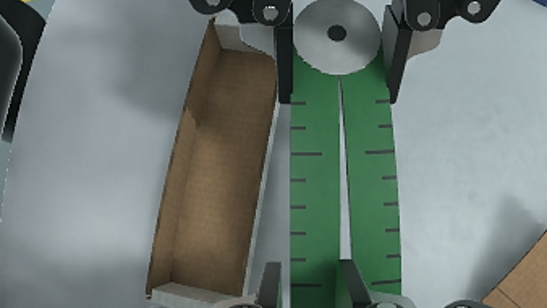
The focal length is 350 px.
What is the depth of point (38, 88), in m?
0.251
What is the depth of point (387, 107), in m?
0.134
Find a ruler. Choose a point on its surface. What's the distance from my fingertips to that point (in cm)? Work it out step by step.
Where the fingertips would meet: at (309, 286), depth ≈ 12.4 cm
Ruler: at (324, 57), depth ≈ 13.7 cm
Forward = object depth − fingertip depth = 13.7 − 12.4 = 1.3 cm
Right of the fingertips ≈ 0.6 cm
Down from the fingertips ≈ -8.7 cm
Total distance = √(forward² + right² + down²) = √(1.3² + 0.6² + (-8.7)²) = 8.8 cm
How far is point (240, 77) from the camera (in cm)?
24.7
